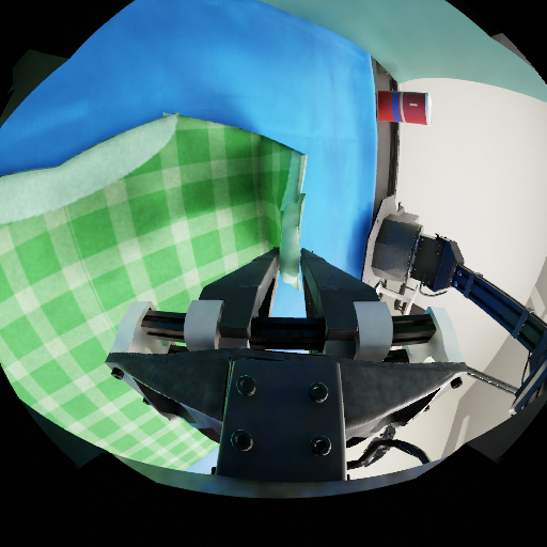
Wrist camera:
* **the surface at (293, 115) ↔ the can at (394, 103) distance (cm):** 25.0
* **nearer to lens (the can at (394, 103) / the surface at (178, 434)):** surface at (178, 434)
* **distance camera to the surface at (466, 270) (cm):** 28.0
* **direct distance the surface at (178, 434)–the surface at (207, 517) (cm):** 26.5
* **distance camera to the surface at (298, 33) (cm):** 15.3
* **the surface at (207, 517) observed depth (cm):** 2.5
* **the surface at (293, 115) distance from lens (cm):** 19.9
